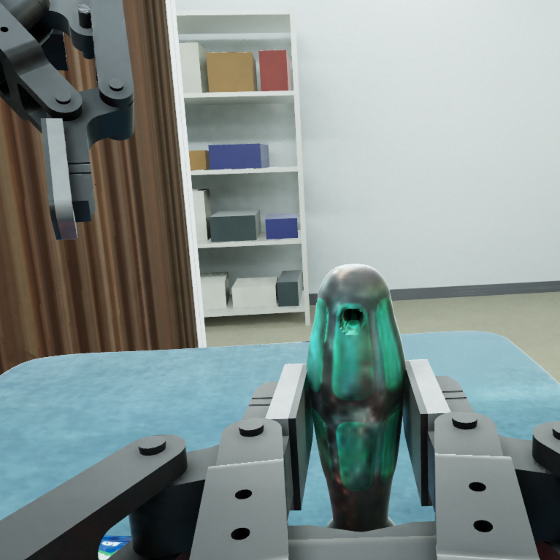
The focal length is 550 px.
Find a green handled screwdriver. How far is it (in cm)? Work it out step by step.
Pixel: (353, 374)
Endpoints: (309, 398), (404, 398)
Apparent span = 404 - 309 = 95 px
Actual span ≈ 2.5 cm
Depth = focal length · actual span / apparent span = 550 · 2.5 / 95 = 14.5 cm
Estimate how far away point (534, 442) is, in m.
0.105
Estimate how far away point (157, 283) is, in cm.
122.3
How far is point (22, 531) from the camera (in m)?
0.082
